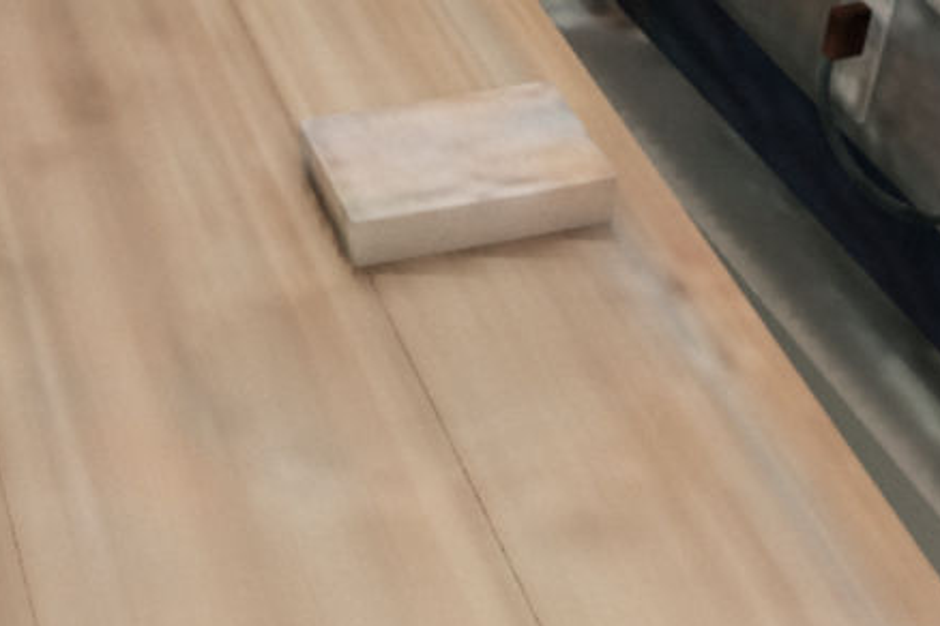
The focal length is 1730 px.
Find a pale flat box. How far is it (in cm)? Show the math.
Location: (468, 198)
Opposite edges: (315, 195), (598, 148)
Size in the image = √((598 - 315)² + (195 - 148)²) = 287 px
Actual size ≈ 11.8 cm
Depth = focal length · actual size / size in the image = 1730 · 11.8 / 287 = 71.1 cm
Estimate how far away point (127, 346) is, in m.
0.648
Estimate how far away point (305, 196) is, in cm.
72.0
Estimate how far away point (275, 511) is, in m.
0.596
